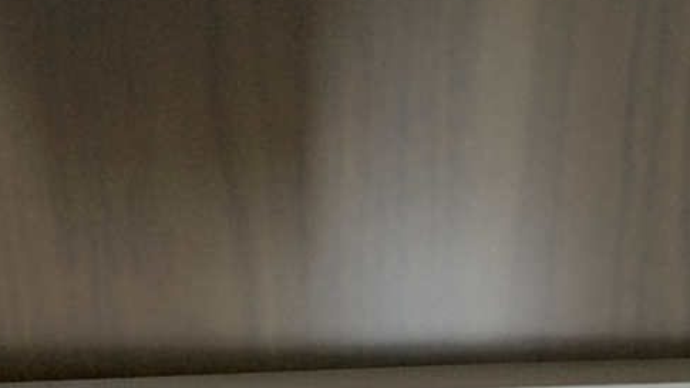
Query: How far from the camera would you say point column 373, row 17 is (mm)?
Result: 178 mm
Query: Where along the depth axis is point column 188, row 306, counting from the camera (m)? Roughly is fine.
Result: 0.19 m
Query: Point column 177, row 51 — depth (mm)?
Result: 177 mm
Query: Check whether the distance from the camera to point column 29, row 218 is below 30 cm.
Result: yes
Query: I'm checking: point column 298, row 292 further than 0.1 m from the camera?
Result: yes
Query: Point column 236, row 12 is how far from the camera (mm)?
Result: 176 mm
